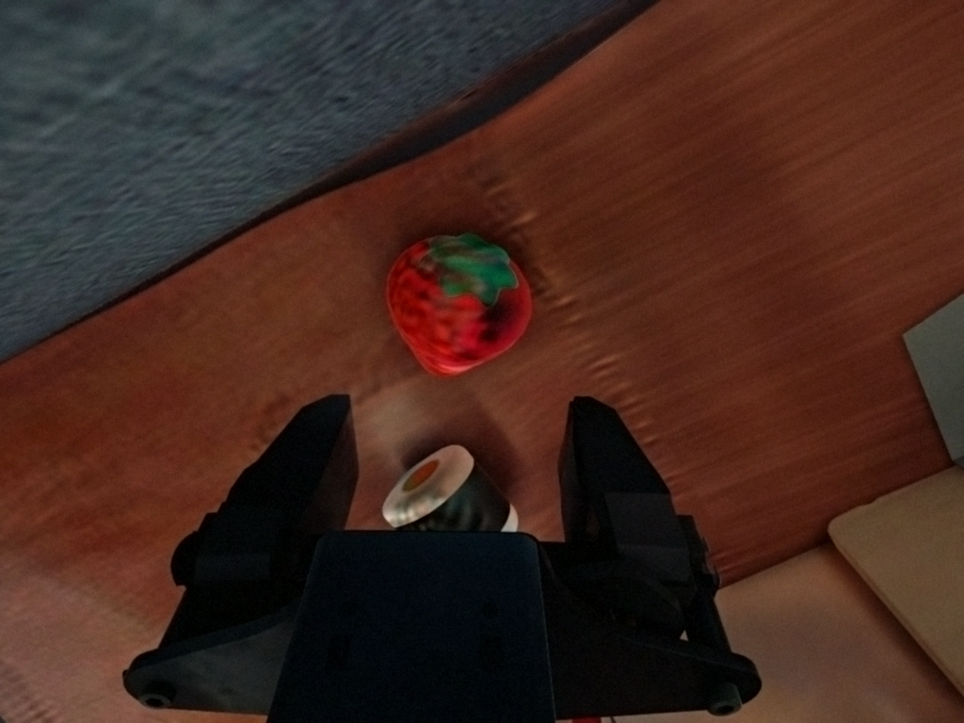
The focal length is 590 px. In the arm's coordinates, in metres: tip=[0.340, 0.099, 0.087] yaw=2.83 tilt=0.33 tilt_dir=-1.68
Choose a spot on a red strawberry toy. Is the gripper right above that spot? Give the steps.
Red strawberry toy: at (453, 295)
Spot straight below the gripper: (473, 369)
Offset right in the image ≈ -0.002 m
Offset up in the image ≈ 0.033 m
Image right, in the arm's axes = (cos(yaw), sin(yaw)) = (cos(2.83), sin(2.83)) = (-0.952, 0.307)
Image up, in the arm's axes = (-sin(yaw), cos(yaw)) = (-0.307, -0.952)
Move = offset right · image right + offset up · image up = -0.002 · (-0.952, 0.307) + 0.033 · (-0.307, -0.952) = (-0.008, -0.032) m
New position = tip + move = (0.340, 0.099) + (-0.008, -0.032) = (0.332, 0.067) m
Distance to move = √((-0.008)² + (-0.032)²) = 0.033 m
Lined up (within 0.02 m)? 0.033 ≥ 0.02, so no
